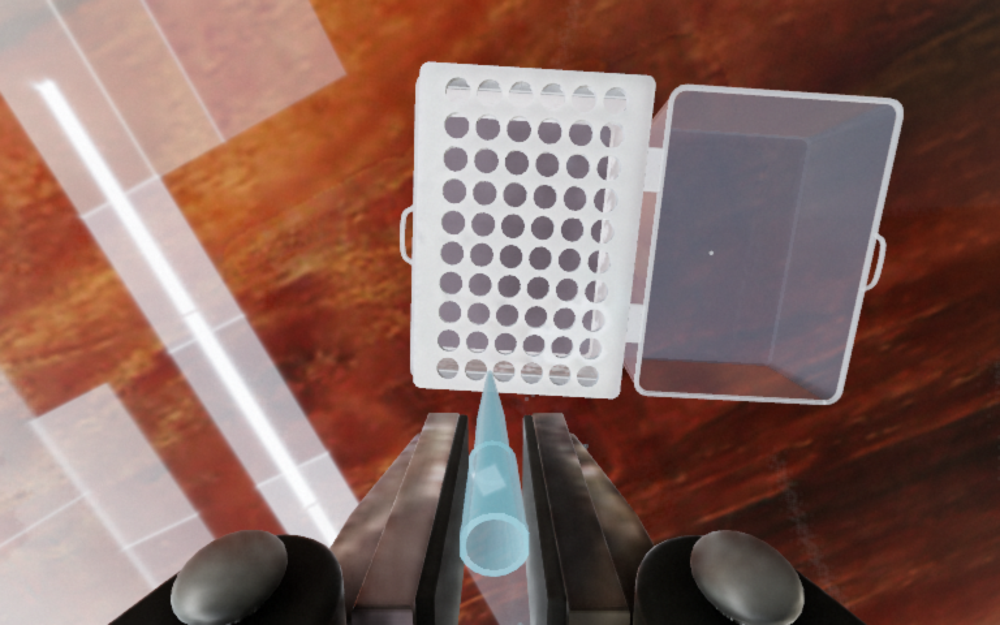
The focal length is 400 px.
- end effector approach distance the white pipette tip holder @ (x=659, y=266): 13.6 cm
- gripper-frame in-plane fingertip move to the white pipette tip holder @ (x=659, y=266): 7.9 cm to the right, 2.7 cm up
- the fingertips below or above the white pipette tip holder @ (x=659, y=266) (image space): below
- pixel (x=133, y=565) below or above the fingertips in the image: below
